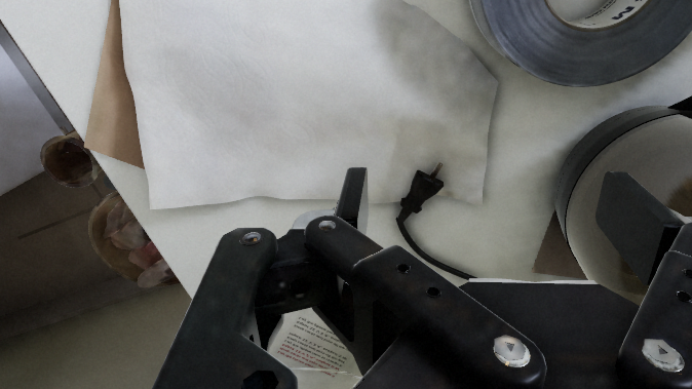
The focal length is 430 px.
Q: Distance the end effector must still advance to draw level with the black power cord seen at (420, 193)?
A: 165 millimeters.
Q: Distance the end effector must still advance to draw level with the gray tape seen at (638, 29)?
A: 140 millimeters.
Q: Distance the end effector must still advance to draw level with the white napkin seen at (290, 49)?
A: 167 millimeters.
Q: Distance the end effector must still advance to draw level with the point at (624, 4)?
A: 161 millimeters.
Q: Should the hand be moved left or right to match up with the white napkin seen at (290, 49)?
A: Left.
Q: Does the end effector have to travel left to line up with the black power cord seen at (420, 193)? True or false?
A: True.
